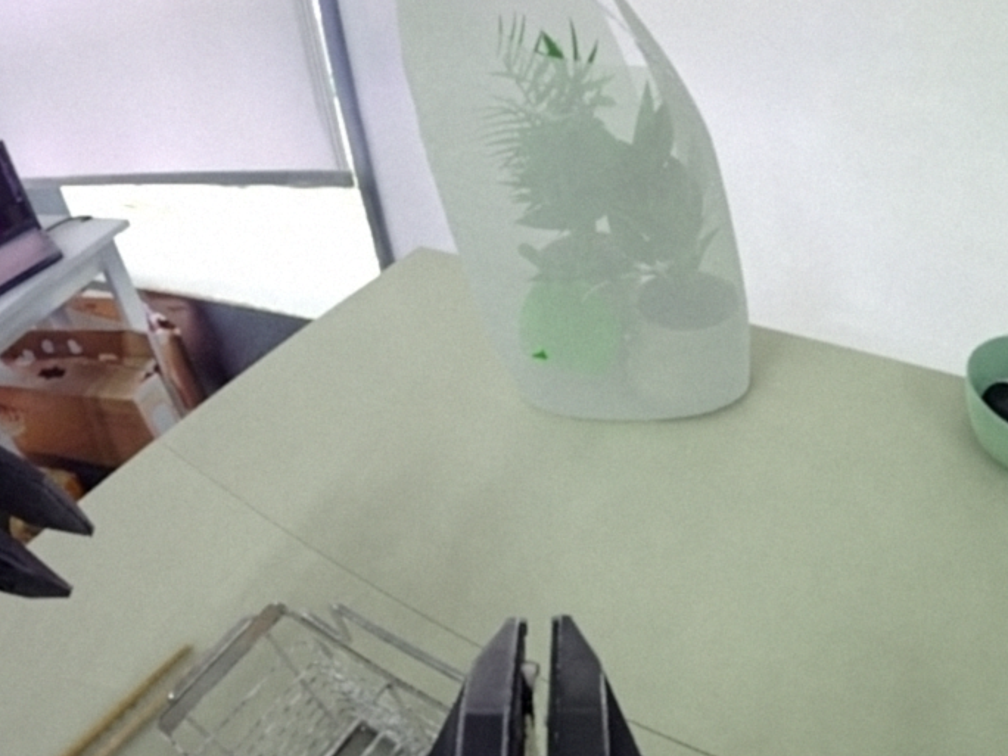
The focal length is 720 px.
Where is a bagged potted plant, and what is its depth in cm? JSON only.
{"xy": [548, 249], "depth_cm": 44.9}
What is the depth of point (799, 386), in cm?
59.2
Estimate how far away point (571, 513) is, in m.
0.506
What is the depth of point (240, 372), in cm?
169.7
